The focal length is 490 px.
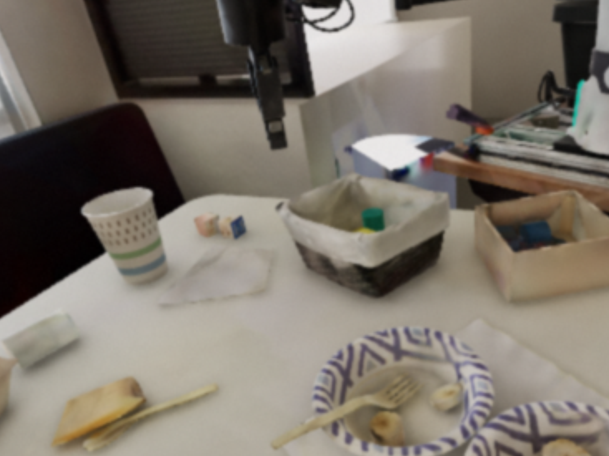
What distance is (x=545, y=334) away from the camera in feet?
1.515

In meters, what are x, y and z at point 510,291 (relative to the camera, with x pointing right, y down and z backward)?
(0.231, 0.072, -0.508)

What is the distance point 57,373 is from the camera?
0.564m

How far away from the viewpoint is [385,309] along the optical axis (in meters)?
0.552

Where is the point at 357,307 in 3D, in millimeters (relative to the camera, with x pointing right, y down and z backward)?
(69, 97, -566)

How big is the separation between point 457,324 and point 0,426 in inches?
18.15

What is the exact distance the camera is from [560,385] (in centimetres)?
39.4

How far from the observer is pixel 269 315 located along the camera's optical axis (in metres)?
0.585

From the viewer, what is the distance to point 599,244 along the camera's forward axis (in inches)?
19.02

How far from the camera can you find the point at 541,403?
0.342 m

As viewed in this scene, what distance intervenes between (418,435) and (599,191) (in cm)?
51.4

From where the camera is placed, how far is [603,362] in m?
0.412

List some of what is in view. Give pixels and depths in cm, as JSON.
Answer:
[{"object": "wooden box", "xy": [573, 261], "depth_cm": 49.2}, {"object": "lined basket", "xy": [349, 261], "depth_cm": 55.7}, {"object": "white patterned paper cup", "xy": [116, 231], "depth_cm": 66.5}]
